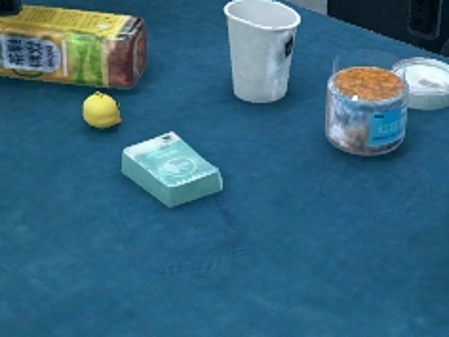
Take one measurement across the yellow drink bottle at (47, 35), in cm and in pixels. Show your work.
Actual span ≈ 7.0 cm
Edge pixels: (43, 79), (50, 8)
Apparent span = √((50 - 43)² + (79 - 8)²) = 71 px
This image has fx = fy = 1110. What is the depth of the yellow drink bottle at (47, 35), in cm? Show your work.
Distance from the camera = focal length × actual span / apparent span = 1110 × 7.0 / 71 = 109.4 cm
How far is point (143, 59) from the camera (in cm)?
108.7
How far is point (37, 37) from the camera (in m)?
1.039
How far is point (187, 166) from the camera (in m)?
0.908
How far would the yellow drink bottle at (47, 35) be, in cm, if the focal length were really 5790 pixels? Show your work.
Distance from the camera = focal length × actual span / apparent span = 5790 × 7.0 / 71 = 570.8 cm
